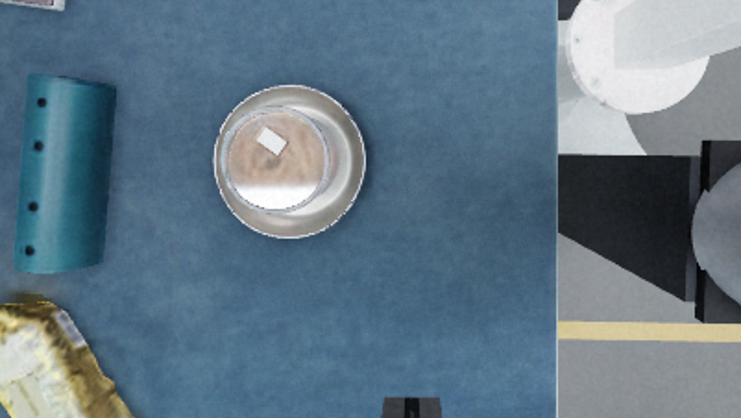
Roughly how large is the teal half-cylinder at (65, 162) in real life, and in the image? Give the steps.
Physical span ≈ 16.4 cm
Edge pixels: (57, 271), (72, 77)
Span in the image = √((72 - 57)² + (271 - 77)²) = 195 px
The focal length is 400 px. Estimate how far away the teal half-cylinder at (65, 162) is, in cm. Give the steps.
Distance from the camera = focal length × physical span / span in the image = 400 × 16.4 / 195 = 33.6 cm
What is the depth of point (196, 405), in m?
0.38
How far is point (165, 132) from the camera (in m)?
0.38
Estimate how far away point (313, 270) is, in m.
0.38
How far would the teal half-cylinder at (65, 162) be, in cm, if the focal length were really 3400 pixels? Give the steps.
Distance from the camera = focal length × physical span / span in the image = 3400 × 16.4 / 195 = 285.9 cm
